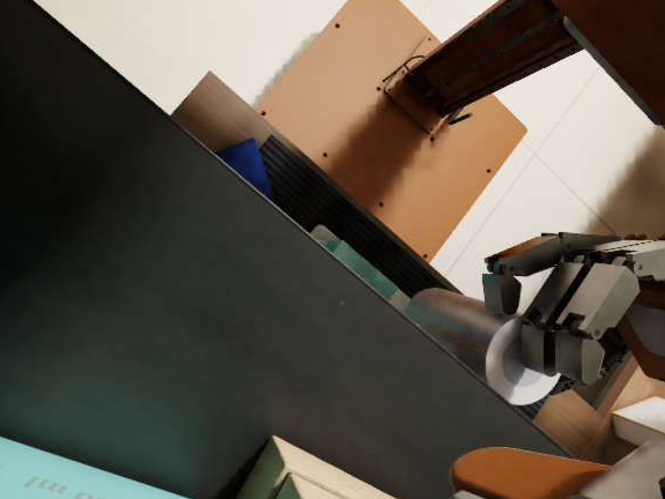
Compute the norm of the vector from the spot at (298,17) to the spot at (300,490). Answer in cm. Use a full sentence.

The straight-line distance between the spot at (298,17) and the spot at (300,490) is 163.0 cm.

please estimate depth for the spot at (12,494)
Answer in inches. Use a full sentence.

From the lens, the spot at (12,494) is about 4.6 in away.

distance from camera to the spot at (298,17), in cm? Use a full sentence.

Relative to the camera, the spot at (298,17) sits at a depth of 157.0 cm.

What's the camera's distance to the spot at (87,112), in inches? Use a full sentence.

From the lens, the spot at (87,112) is about 5.8 in away.

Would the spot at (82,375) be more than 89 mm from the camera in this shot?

Yep

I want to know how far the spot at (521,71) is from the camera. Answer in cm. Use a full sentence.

The estimated depth of the spot at (521,71) from the camera is 99.8 cm.

